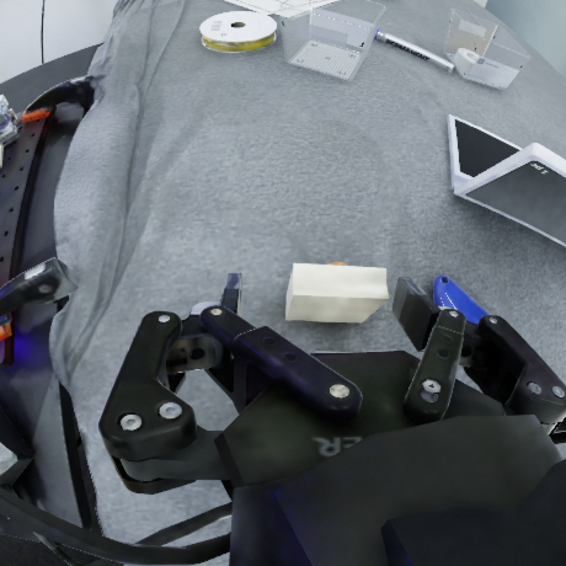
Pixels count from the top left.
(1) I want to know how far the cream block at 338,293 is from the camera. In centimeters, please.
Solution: about 16.4 centimeters
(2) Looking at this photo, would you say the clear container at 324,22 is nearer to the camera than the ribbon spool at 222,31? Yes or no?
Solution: yes
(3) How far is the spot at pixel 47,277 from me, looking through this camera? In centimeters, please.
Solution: about 16.8 centimeters
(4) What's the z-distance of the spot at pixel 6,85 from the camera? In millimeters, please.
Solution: about 309 millimeters
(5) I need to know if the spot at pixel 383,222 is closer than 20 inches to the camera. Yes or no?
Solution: yes
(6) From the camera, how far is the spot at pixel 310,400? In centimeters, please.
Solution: about 7.4 centimeters
